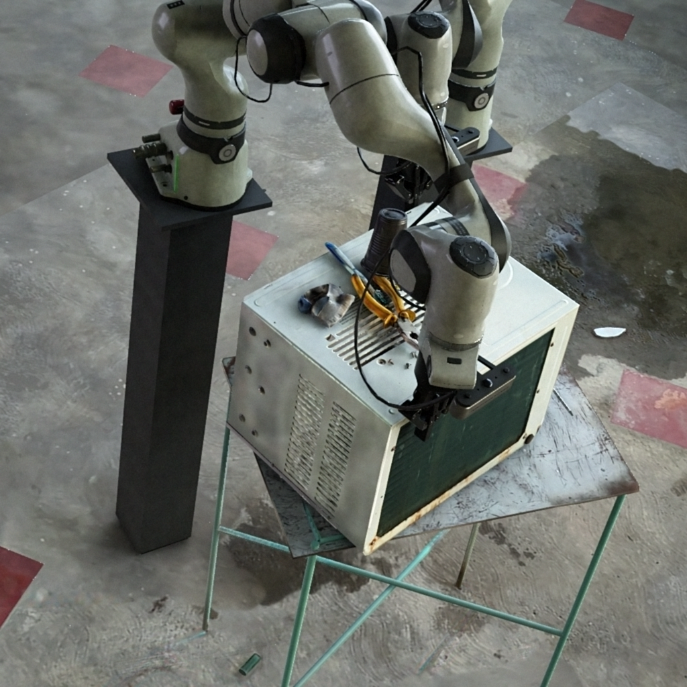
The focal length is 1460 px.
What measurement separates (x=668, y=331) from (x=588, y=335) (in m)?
0.253

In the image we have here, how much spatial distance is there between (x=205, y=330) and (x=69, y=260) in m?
1.230

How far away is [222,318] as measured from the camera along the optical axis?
395.4cm

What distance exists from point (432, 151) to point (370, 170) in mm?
444

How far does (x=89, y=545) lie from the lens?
3.308 meters

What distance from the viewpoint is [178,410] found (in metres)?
3.040

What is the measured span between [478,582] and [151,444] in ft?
2.848

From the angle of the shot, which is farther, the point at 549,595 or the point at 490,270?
the point at 549,595

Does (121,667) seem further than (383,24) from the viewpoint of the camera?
Yes

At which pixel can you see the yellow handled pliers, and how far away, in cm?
(396,321), 229.9 cm

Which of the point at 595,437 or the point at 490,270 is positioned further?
the point at 595,437

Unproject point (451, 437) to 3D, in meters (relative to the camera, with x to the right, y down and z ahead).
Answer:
(0.175, 0.152, 2.360)

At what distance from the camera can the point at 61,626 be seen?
3.136 meters

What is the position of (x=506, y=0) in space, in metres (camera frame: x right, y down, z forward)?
(0.299, -0.632, 2.682)

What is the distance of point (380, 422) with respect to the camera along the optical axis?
2.177 metres

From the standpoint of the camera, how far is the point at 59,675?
304.8cm

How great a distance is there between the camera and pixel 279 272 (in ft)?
13.555

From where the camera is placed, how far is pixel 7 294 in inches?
153.18
